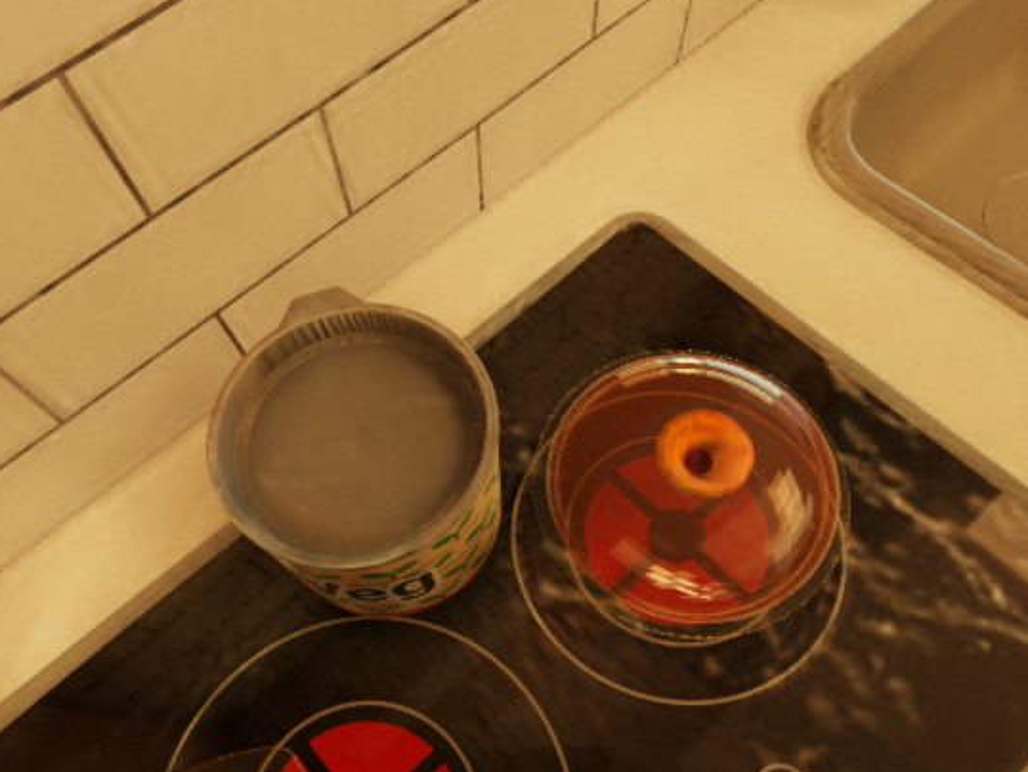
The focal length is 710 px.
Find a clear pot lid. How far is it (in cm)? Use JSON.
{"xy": [663, 501], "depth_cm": 18.6}
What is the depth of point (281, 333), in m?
0.168
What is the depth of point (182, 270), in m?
0.181
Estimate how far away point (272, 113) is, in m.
0.167
